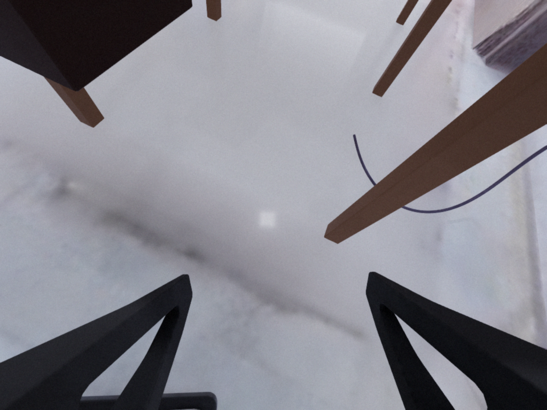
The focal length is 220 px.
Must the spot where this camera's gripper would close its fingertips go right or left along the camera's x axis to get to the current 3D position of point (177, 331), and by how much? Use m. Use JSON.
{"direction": "left", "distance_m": 0.045}

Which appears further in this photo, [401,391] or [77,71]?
[77,71]

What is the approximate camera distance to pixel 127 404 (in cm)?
7.8

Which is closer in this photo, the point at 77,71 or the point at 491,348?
the point at 491,348

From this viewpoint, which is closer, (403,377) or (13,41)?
(403,377)

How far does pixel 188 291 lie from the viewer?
11.0 centimetres

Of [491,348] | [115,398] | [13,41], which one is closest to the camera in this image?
[491,348]

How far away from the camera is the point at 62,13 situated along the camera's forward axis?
0.771 feet

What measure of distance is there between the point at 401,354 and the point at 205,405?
0.612 metres

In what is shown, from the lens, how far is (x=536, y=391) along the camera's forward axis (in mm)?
41

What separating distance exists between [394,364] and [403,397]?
0.033 feet

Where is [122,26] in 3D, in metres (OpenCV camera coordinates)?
(-0.205, -0.242, 0.301)

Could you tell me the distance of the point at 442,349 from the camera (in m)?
0.063

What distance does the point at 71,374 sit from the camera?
1.99 inches

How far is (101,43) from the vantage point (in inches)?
11.23

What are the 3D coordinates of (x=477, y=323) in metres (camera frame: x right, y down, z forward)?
(0.056, 0.033, 0.061)

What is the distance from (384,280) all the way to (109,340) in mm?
100

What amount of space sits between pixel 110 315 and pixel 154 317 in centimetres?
1.5

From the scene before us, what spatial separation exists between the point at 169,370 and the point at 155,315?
2.9 cm

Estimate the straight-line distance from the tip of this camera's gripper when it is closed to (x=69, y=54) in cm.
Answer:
35.3

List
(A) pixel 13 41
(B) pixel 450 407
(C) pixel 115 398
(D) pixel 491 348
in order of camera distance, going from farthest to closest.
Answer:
(C) pixel 115 398 → (A) pixel 13 41 → (B) pixel 450 407 → (D) pixel 491 348

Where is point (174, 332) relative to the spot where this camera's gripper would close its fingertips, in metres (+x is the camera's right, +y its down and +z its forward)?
(-0.045, 0.015, -0.017)

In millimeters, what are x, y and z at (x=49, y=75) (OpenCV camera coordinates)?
(-278, -161, 276)

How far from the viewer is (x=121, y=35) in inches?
11.99

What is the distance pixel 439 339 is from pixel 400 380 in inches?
1.35

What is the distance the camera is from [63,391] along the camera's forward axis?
0.049 meters

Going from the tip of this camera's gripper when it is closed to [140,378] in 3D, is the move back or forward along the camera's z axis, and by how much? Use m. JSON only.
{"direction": "back", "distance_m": 0.030}
